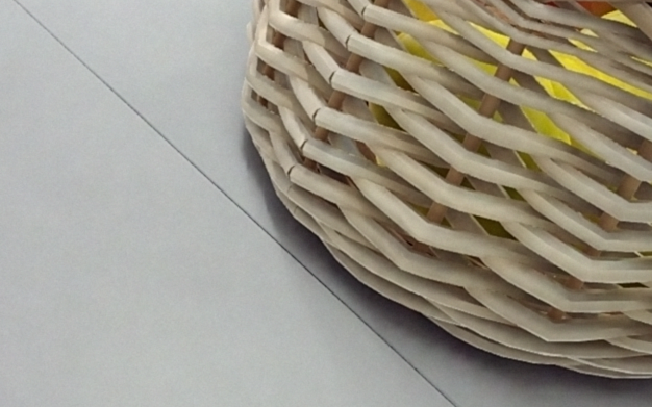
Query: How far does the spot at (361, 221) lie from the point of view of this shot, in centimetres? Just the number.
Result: 20.8
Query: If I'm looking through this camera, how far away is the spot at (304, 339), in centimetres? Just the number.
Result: 21.4
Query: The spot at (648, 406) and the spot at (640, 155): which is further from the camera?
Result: spot at (648, 406)
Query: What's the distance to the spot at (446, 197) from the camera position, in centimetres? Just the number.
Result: 18.7
